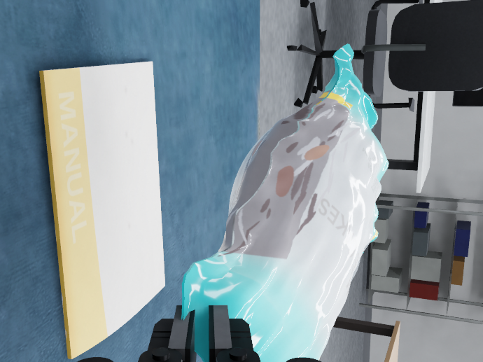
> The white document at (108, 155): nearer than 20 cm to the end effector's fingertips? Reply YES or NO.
NO
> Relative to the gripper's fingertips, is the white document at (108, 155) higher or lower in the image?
higher
